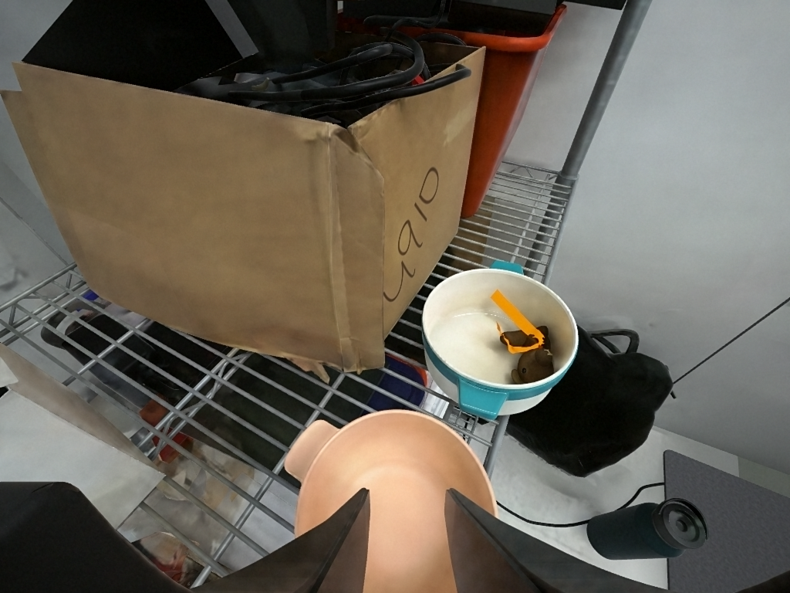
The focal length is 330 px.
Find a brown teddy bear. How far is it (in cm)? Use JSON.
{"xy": [541, 358], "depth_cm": 28.0}
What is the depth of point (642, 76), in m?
0.48
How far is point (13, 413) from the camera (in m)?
0.16
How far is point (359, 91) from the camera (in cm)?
20.0
